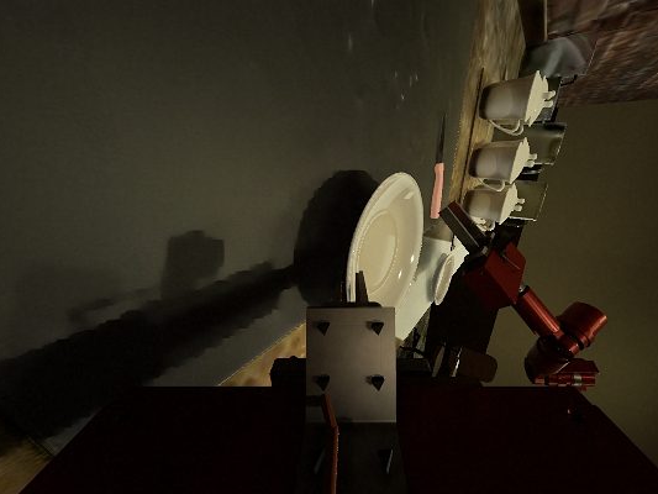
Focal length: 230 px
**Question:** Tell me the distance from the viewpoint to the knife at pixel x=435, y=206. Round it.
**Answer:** Roughly 16 inches.

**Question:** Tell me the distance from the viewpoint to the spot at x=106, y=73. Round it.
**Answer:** Roughly 4 inches.

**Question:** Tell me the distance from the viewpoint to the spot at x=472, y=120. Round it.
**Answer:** Roughly 20 inches.

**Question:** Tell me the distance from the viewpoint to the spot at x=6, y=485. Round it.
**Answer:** Roughly 5 inches.

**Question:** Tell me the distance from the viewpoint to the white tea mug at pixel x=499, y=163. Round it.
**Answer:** Roughly 20 inches.

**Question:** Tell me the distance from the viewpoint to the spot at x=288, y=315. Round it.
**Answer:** Roughly 9 inches.

